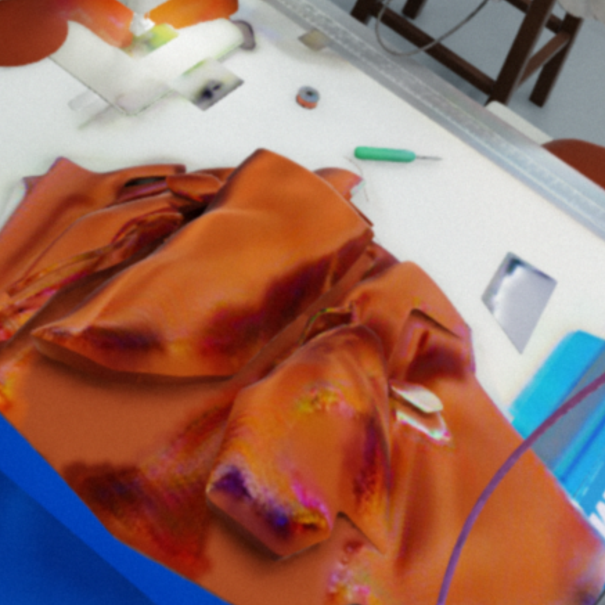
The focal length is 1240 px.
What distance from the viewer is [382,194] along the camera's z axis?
1.090 m

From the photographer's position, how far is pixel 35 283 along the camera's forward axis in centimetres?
86.1

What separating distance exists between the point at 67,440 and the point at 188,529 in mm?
98

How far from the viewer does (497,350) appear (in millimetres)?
1015

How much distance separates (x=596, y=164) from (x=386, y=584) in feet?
2.888

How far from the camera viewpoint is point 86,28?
1.115m

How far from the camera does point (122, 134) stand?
104.7 centimetres

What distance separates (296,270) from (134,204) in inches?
5.36

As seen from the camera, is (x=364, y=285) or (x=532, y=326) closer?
(x=364, y=285)

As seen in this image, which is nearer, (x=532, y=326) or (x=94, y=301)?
(x=94, y=301)

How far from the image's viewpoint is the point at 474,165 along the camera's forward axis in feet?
3.764

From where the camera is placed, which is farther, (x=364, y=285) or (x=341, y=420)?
(x=364, y=285)

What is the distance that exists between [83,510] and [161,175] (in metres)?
0.274

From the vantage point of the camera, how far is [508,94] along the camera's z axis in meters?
2.122

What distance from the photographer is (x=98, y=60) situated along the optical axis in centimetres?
109.4

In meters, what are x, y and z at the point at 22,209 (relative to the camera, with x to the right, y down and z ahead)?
(-0.212, -0.071, 0.940)

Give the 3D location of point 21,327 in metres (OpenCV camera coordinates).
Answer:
(-0.189, 0.017, 0.840)
